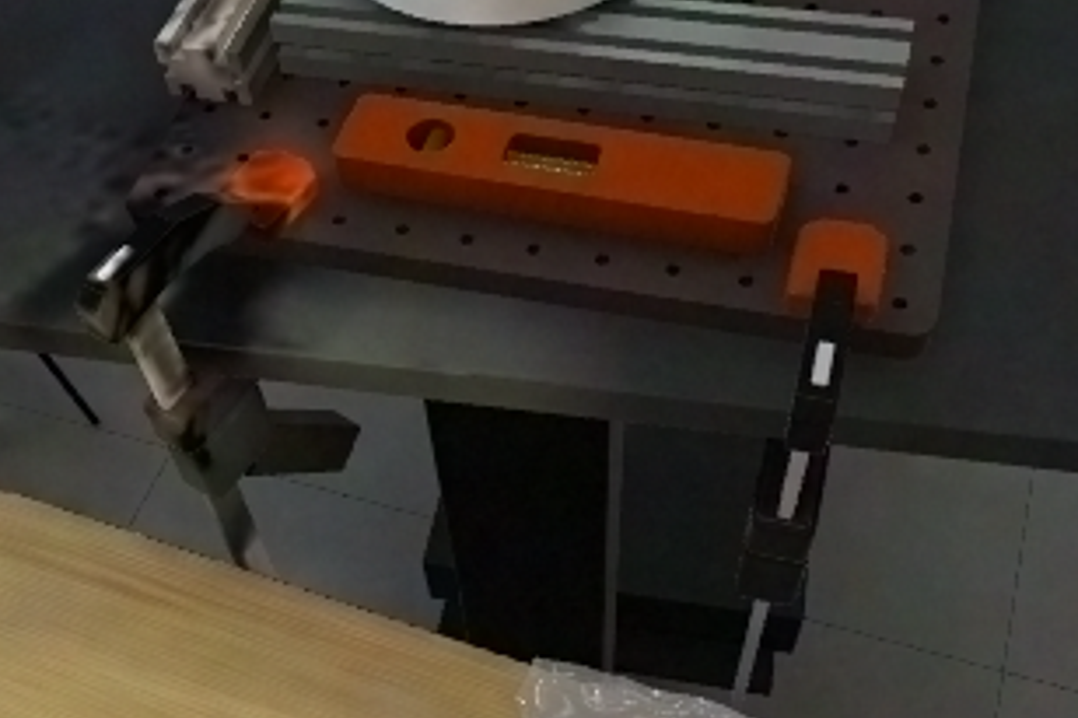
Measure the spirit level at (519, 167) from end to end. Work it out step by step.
Actual size: about 16.5 cm
Opposite edges: (336, 141), (783, 206)
Size in the image = sqrt((783 - 336)^2 + (206 - 141)^2) = 452 px
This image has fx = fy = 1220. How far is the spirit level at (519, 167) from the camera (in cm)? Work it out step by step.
Depth = focal length * actual size / size in the image = 1220 * 16.5 / 452 = 44.5 cm
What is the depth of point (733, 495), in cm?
144.9
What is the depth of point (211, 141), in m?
0.496
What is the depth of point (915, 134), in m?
0.452
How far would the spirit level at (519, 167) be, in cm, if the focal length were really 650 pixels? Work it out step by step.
Depth = focal length * actual size / size in the image = 650 * 16.5 / 452 = 23.7 cm
